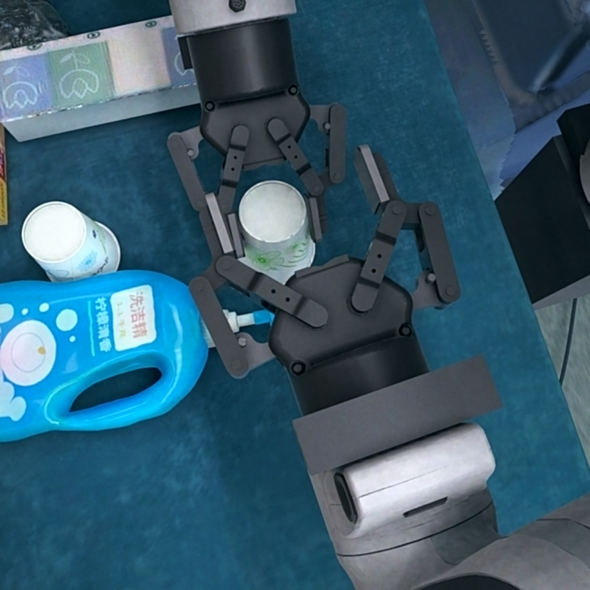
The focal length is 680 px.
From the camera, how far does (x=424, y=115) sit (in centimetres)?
68.3

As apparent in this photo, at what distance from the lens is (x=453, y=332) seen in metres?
0.641

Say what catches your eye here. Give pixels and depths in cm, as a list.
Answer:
- blue detergent bottle (44, 316): 57.5 cm
- white paper cup (76, 252): 56.5 cm

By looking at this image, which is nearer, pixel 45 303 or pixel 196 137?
pixel 196 137

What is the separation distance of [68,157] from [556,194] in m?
0.495

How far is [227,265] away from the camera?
0.377 metres

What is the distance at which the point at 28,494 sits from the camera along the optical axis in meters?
0.605

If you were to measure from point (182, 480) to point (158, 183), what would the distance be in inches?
11.07

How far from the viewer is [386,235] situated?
0.384m

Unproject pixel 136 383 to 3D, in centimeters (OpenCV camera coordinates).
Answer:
(-14.5, 8.1, 62.6)

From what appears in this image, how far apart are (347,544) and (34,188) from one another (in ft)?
1.578

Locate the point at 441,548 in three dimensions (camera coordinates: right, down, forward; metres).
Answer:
(0.069, 0.119, 0.321)

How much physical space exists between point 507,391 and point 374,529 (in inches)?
13.62

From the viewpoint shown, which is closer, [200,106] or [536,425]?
[536,425]

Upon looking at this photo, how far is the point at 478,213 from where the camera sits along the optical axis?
664mm

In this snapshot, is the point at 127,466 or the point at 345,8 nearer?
the point at 127,466

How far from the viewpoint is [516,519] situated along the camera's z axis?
609mm

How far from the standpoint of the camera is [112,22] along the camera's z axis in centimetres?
69.7
